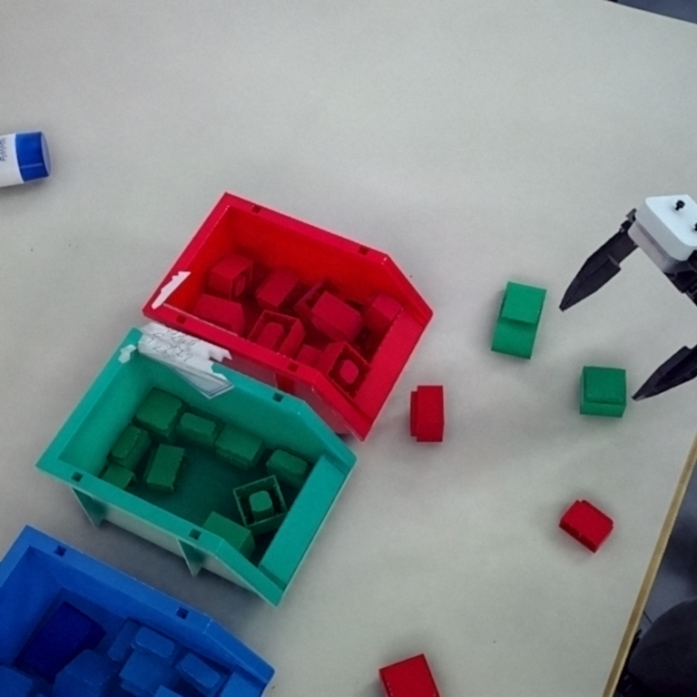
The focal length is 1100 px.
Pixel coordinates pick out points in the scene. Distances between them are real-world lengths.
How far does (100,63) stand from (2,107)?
0.098 metres

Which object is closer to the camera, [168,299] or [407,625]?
[407,625]

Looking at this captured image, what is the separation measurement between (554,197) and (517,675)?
399 millimetres

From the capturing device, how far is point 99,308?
874 mm

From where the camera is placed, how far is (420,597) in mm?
743

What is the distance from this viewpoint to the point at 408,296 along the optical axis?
805mm

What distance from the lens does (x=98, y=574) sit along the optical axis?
67.3 centimetres

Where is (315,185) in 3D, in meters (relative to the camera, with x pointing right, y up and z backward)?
(-0.028, 0.138, -0.931)

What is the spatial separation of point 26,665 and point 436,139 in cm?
53.8

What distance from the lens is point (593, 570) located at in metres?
0.749

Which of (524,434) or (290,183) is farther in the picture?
(290,183)

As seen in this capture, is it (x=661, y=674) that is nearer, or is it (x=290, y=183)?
(x=290, y=183)

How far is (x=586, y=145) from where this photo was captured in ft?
3.098

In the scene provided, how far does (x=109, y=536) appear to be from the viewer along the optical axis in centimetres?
77.3

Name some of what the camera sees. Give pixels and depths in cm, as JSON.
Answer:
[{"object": "small red block", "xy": [590, 525], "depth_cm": 75.0}, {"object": "large green block", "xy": [517, 343], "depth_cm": 82.9}, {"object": "green square block", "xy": [604, 389], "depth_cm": 79.5}]

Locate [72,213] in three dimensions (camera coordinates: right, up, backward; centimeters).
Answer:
(-23.3, 11.3, -92.4)

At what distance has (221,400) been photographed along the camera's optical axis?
0.770m

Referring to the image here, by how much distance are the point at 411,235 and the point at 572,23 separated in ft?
0.947
